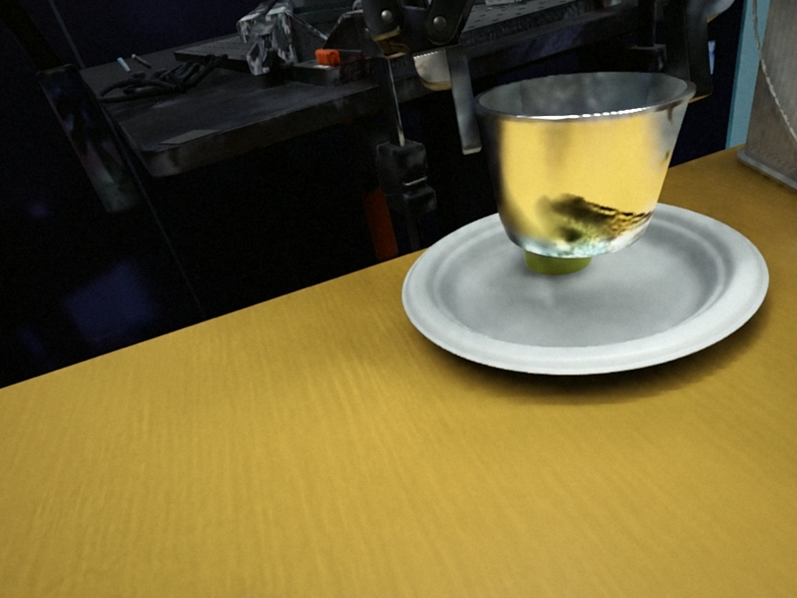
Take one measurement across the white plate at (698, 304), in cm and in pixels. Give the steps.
Physical size ~ 16.4 cm
Edge pixels: (403, 302), (768, 279)
Apparent size = sqrt((768 - 403)**2 + (302 - 279)**2) = 366 px
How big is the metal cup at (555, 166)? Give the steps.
Physical size ~ 6.4 cm
Edge pixels: (490, 173), (671, 156)
Apparent size = sqrt((671 - 490)**2 + (173 - 156)**2) = 182 px
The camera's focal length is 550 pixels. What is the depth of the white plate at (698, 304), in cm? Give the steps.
Depth = focal length * physical size / apparent size = 550 * 16.4 / 366 = 24.6 cm
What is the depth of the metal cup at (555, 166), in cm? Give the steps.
Depth = focal length * physical size / apparent size = 550 * 6.4 / 182 = 19.3 cm
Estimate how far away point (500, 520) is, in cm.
18.4
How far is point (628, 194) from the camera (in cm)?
19.6
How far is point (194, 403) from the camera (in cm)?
27.1
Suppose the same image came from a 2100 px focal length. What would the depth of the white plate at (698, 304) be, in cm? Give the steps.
Depth = focal length * physical size / apparent size = 2100 * 16.4 / 366 = 94.1 cm
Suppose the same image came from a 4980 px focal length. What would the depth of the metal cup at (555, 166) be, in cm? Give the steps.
Depth = focal length * physical size / apparent size = 4980 * 6.4 / 182 = 175.1 cm
